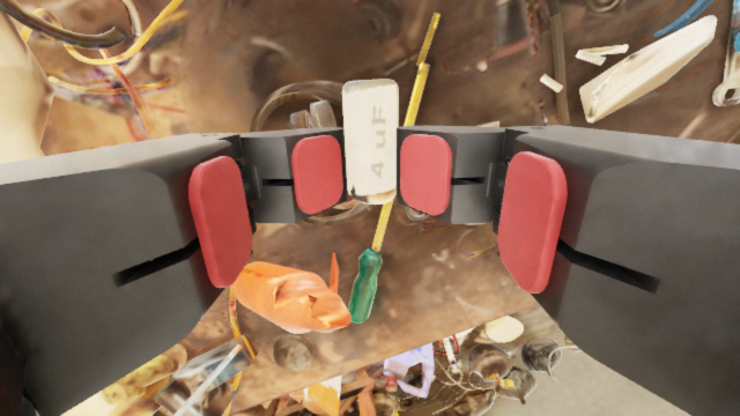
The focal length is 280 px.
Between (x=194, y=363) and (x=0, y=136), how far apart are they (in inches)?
10.80

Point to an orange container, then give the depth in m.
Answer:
(295, 290), 0.210 m

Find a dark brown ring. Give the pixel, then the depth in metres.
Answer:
[323, 87], 0.208 metres

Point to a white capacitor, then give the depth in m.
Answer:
(376, 147), 0.136 m

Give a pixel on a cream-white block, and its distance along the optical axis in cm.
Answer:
[601, 98], 20.0 cm

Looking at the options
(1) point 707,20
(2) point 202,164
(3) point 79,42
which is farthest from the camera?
(3) point 79,42

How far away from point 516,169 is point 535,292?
33 millimetres

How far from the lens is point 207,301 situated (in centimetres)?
7.0

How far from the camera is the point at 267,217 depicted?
0.125m

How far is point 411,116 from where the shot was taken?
22.9cm

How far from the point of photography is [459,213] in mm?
118

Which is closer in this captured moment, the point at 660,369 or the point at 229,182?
the point at 660,369

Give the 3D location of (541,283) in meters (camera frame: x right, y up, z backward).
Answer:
(0.040, -0.018, -0.066)

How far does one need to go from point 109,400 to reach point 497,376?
128.3cm

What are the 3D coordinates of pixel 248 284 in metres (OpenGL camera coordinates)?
(-0.109, -0.069, -0.251)

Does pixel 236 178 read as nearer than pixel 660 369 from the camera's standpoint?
No

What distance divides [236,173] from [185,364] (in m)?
0.378

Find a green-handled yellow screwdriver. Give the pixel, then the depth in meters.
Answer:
(371,261), 0.266 meters

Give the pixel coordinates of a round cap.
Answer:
(283, 351)

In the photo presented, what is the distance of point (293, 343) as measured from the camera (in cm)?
32.2

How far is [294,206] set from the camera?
0.122m

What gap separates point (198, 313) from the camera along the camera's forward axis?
0.067 m

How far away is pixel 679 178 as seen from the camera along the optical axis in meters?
0.042
